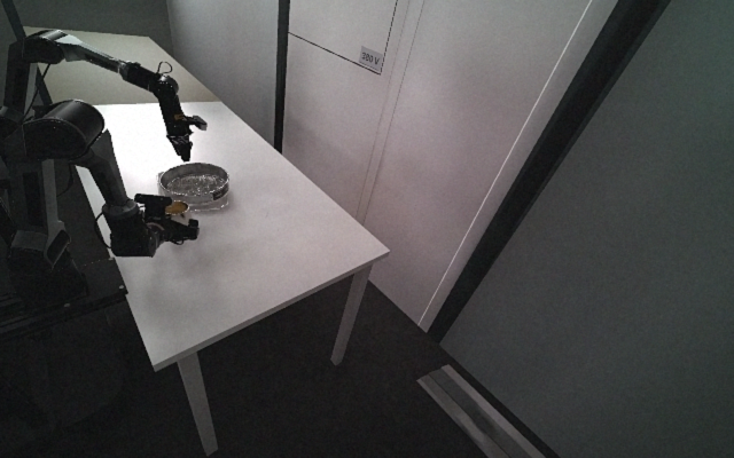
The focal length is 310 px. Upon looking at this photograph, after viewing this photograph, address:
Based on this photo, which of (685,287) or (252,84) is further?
(252,84)

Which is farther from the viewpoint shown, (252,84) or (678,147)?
(252,84)

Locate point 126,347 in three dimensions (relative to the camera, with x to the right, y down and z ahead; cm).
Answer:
(-103.8, 51.3, 134.0)

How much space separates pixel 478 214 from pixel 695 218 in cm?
61.7

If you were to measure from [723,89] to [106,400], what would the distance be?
1.95 m

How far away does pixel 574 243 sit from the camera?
106.8 centimetres

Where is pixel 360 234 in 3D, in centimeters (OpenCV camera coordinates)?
(-2.2, 1.8, 108.5)

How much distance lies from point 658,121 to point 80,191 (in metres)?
2.89

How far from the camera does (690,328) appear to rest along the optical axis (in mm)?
919

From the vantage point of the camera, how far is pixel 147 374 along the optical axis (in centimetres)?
127.5

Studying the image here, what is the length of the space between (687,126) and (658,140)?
5.9 centimetres

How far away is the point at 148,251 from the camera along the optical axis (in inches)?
25.52

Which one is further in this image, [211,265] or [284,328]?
[284,328]

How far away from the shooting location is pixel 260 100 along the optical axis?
86.20 inches

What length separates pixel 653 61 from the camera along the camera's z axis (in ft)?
2.64

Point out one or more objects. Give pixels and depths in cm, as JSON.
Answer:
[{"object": "silver sieve", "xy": [173, 175], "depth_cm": 107.5}]

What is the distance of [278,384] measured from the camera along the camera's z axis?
1357mm

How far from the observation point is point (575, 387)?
4.021ft
